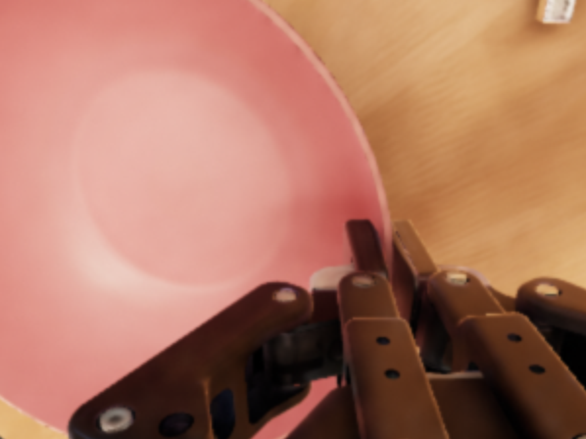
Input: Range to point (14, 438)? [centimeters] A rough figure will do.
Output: Maybe 34cm.
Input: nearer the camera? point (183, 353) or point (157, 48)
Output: Point (183, 353) is closer to the camera.
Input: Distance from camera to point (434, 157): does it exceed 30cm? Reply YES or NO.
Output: NO
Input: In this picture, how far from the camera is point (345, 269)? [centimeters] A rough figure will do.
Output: 14cm from the camera.
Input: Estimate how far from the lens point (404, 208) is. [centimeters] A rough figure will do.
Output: It's about 24cm away.
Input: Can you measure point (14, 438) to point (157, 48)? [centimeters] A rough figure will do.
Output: roughly 28cm
